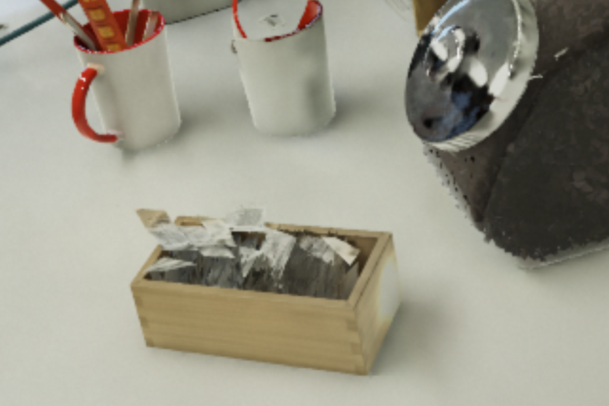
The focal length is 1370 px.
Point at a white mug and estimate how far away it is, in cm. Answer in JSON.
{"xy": [298, 109], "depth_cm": 125.6}
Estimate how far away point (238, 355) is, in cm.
100.9
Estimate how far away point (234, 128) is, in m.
1.314
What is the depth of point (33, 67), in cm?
153.8
